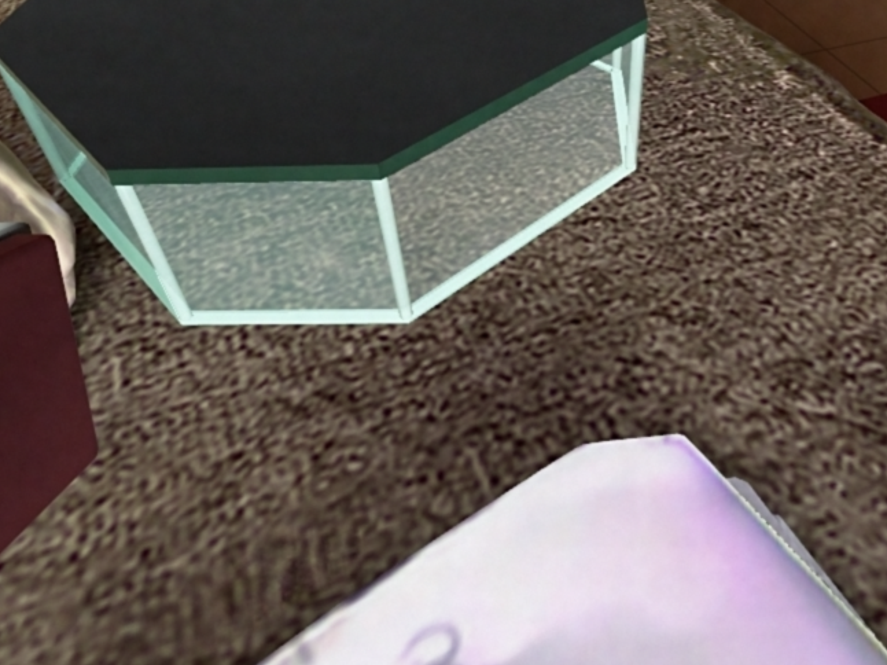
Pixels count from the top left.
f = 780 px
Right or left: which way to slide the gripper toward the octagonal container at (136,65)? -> Left
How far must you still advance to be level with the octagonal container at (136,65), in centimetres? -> 9.5 centimetres
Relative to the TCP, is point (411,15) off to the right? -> No
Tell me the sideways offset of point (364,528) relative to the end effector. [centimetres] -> Left: 3.0 centimetres
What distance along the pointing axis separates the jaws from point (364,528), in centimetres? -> 3.9 centimetres
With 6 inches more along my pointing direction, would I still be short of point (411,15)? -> No
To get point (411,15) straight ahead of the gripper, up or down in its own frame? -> Up
